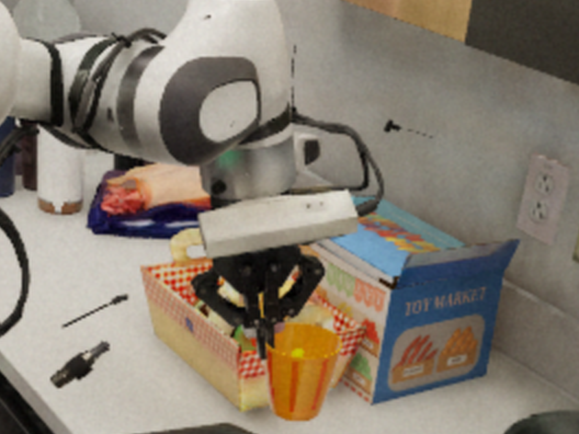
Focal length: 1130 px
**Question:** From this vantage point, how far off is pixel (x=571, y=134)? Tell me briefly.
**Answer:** Around 1.47 meters.

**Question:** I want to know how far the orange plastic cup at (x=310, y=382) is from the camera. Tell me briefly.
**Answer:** Approximately 1.10 meters.

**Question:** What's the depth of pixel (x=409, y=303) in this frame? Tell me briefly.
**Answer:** 1.40 meters, roughly.

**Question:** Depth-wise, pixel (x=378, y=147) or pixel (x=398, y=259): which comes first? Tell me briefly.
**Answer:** Should be pixel (x=398, y=259).

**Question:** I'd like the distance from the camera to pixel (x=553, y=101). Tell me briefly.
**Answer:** Its depth is about 1.49 meters.

